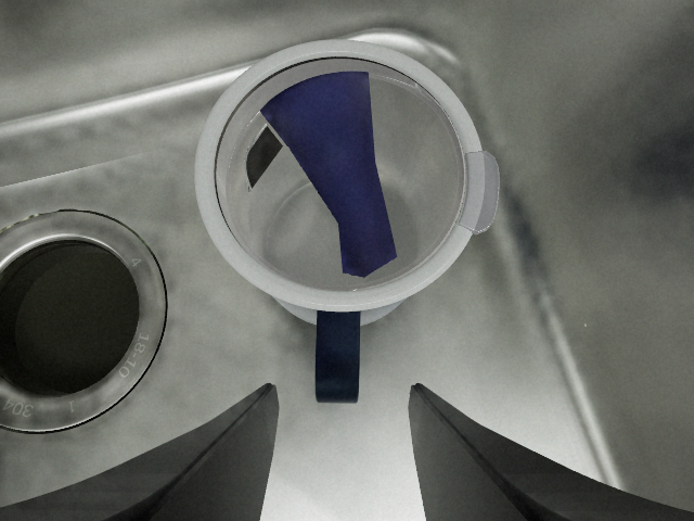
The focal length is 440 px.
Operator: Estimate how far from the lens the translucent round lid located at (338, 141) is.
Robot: I'd estimate 14.5 cm.
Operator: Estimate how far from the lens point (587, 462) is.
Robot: I'd estimate 21.5 cm.
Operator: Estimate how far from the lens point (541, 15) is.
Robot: I'd estimate 19.2 cm.
